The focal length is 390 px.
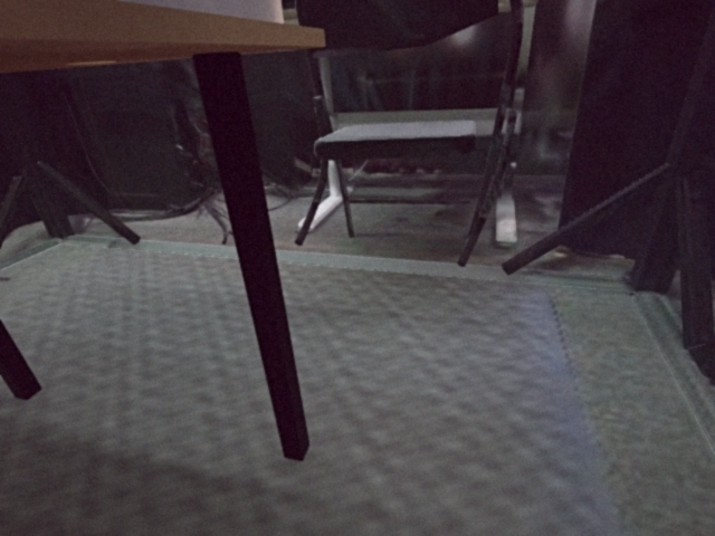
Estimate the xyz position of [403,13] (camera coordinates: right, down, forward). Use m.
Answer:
(0.090, -0.491, 0.752)

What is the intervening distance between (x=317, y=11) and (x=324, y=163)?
0.325 metres

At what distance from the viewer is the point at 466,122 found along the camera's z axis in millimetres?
985

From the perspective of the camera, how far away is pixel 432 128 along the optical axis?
0.927 m

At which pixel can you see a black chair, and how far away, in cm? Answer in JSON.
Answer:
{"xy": [352, 30], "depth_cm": 78.9}

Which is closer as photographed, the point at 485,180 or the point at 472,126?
the point at 472,126

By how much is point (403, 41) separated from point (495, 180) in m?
0.376

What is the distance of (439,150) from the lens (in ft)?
2.745

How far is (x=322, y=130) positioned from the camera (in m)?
0.961

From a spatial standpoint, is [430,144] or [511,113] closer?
[430,144]

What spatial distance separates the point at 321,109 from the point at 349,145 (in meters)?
0.155

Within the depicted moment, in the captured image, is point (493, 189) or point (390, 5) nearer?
point (390, 5)

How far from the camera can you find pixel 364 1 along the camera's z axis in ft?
2.415

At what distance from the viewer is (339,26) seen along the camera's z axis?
2.570ft

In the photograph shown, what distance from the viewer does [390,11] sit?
75.0 cm

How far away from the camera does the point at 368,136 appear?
887 millimetres

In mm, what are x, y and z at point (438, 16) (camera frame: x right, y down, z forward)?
(157, -489, 754)

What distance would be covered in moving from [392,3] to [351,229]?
773mm
